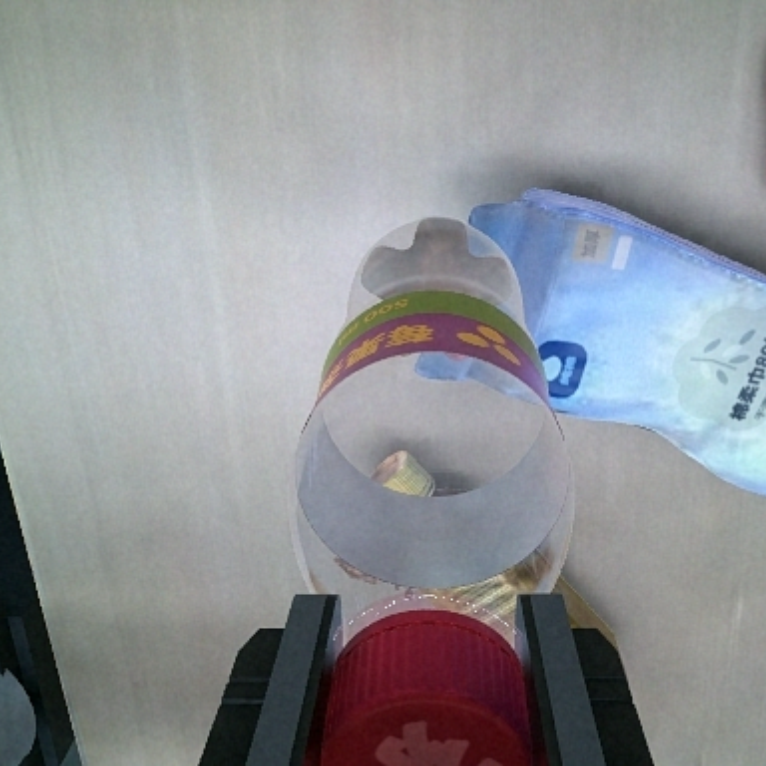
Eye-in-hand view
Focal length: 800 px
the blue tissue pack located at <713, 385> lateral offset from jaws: 13.6cm right
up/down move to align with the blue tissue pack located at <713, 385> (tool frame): 6.2cm down
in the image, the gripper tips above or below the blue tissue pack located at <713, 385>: below
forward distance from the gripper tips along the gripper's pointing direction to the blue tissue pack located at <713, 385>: 26.1cm
